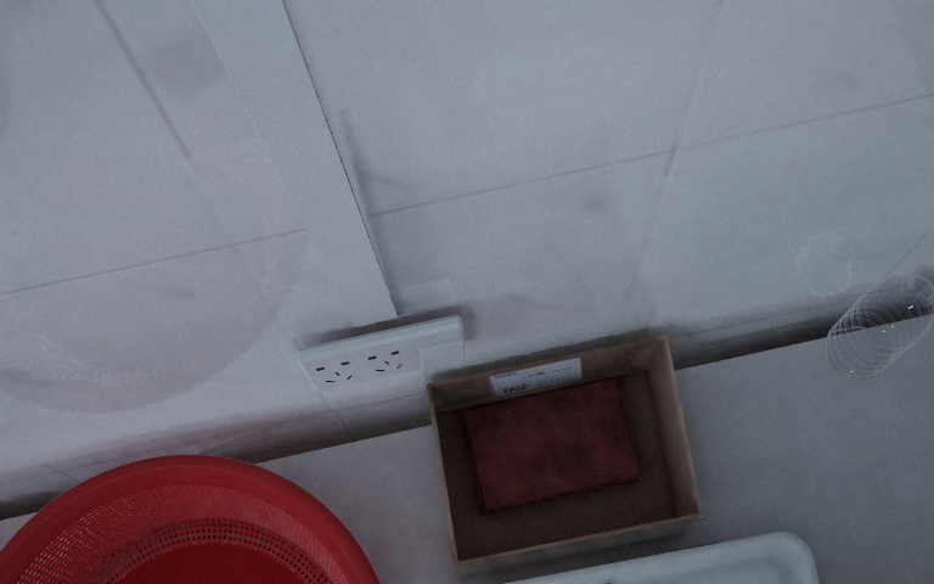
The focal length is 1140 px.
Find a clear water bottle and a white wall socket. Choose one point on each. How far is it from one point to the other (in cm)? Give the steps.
Clear water bottle: at (875, 316), depth ~ 92.0 cm
White wall socket: at (387, 354), depth ~ 81.6 cm
Difference across the image ~ 38.8 cm
Depth difference = 92.0 - 81.6 = 10.4 cm
Total distance = sqrt(difference across the image**2 + depth difference**2) = sqrt(38.8**2 + 10.4**2) = 40.2 cm
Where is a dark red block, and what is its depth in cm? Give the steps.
Position in the image: (504, 459)
Edges: (469, 464), (628, 428)
Apparent size = sqrt((628 - 469)**2 + (464 - 428)**2) = 163 px
True size ~ 14.4 cm
Depth = focal length * true size / apparent size = 1140 * 14.4 / 163 = 100.7 cm
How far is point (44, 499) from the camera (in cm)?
107.4
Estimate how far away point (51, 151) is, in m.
0.49
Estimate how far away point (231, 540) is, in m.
1.00
